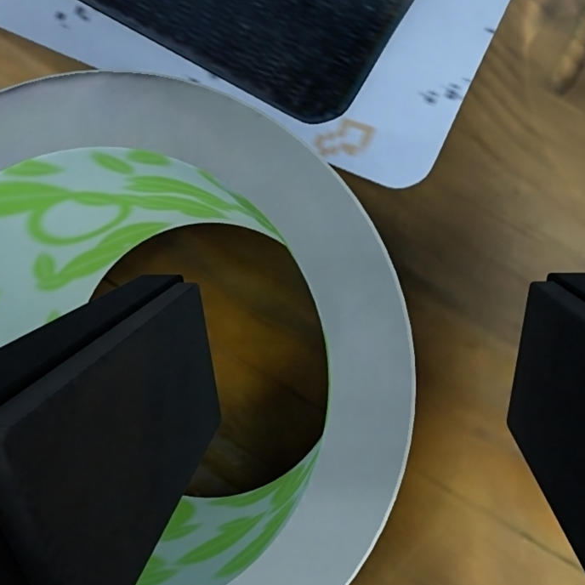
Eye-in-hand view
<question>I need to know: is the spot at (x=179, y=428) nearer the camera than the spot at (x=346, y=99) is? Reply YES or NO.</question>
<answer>YES.</answer>
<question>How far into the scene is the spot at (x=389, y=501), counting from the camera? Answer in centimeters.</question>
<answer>5.7</answer>
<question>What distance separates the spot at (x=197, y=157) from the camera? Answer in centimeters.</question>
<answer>6.8</answer>
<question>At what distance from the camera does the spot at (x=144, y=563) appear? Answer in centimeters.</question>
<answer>4.7</answer>
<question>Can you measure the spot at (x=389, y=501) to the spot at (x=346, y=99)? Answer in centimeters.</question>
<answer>10.0</answer>
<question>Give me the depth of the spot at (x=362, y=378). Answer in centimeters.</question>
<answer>6.0</answer>
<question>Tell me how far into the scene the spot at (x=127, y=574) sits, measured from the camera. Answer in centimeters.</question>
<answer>4.3</answer>
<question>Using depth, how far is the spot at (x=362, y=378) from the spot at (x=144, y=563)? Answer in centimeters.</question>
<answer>3.6</answer>
